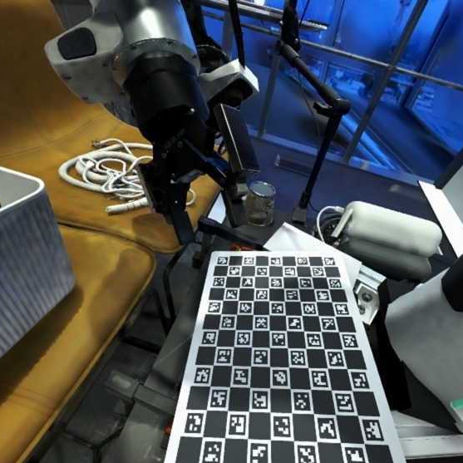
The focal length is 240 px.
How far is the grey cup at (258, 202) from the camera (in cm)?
50.2
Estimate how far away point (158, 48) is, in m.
0.220
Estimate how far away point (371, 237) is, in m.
0.439
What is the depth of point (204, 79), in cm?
26.9
